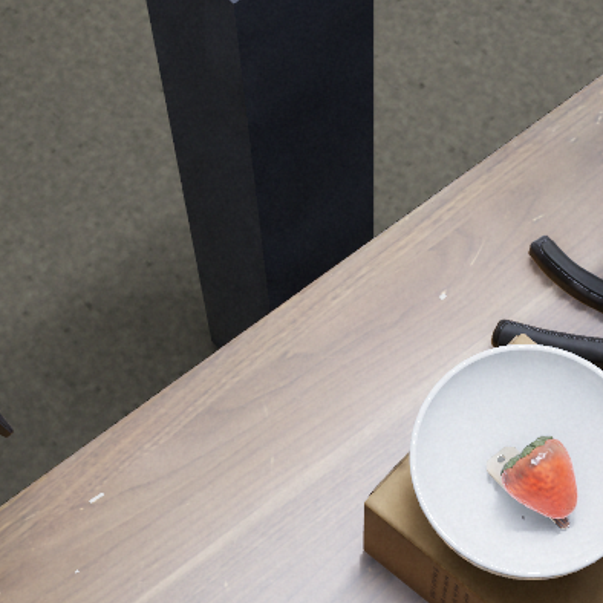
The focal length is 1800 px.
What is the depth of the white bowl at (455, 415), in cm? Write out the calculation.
Actual size ≈ 14.5 cm
Opposite edges: (530, 344), (530, 579)
Apparent size = 579 - 344 = 235 px
Depth = focal length × actual size / apparent size = 1800 × 14.5 / 235 = 111.1 cm
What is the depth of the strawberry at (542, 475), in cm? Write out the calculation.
Actual size ≈ 4.7 cm
Opposite edges: (520, 453), (575, 508)
Apparent size = √((575 - 520)² + (508 - 453)²) = 78 px
Depth = focal length × actual size / apparent size = 1800 × 4.7 / 78 = 108.5 cm
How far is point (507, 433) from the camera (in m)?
1.113
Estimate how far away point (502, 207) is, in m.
1.310
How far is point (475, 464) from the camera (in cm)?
110.3
